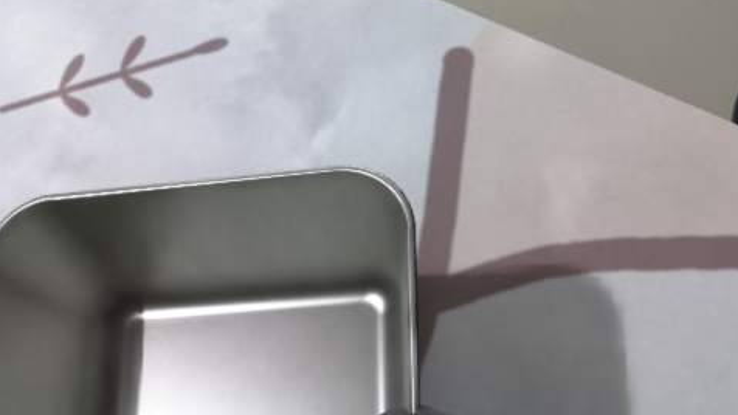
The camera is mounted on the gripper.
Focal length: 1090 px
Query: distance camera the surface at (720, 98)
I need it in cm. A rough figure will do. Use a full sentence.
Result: In camera coordinates, the surface at (720, 98) has a depth of 112 centimetres.
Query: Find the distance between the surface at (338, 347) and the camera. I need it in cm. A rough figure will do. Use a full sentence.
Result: Along the camera's viewing axis, the surface at (338, 347) is 27 centimetres out.
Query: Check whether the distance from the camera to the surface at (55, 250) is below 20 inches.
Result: yes
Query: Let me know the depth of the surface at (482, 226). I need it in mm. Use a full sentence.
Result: The camera sees the surface at (482, 226) at a depth of 312 millimetres.
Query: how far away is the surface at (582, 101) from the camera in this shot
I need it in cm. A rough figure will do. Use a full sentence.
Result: The estimated depth of the surface at (582, 101) from the camera is 32 centimetres.
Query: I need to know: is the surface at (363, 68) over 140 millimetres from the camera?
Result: yes
